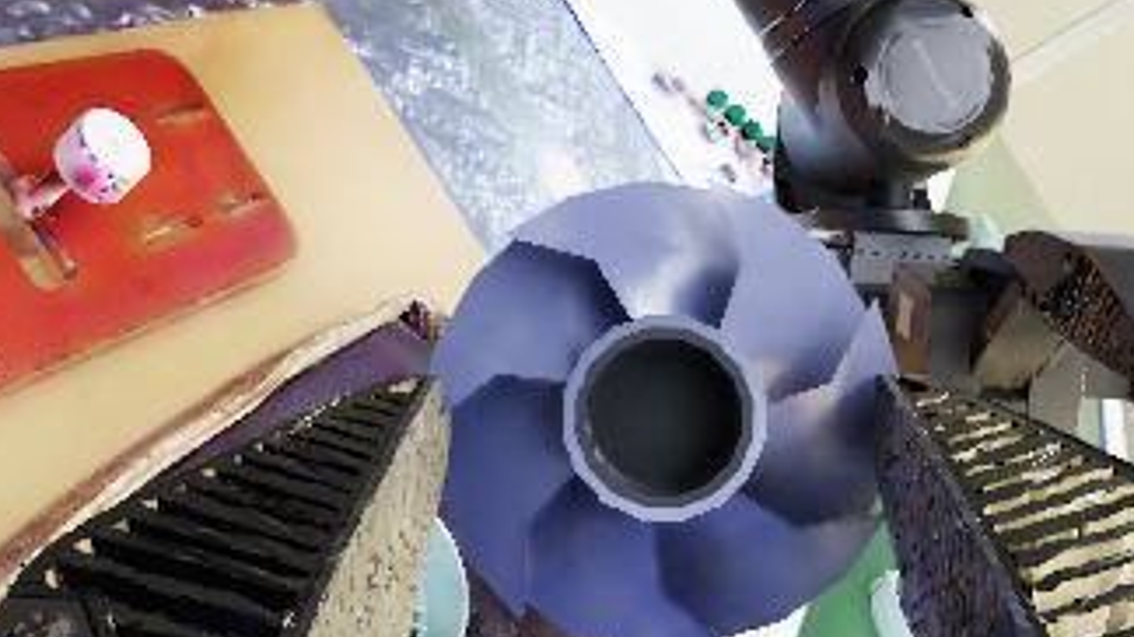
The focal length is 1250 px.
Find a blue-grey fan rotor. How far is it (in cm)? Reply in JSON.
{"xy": [670, 355], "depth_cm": 15.5}
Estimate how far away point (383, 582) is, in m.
0.12
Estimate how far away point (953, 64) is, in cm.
49.5
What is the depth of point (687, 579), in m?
0.15
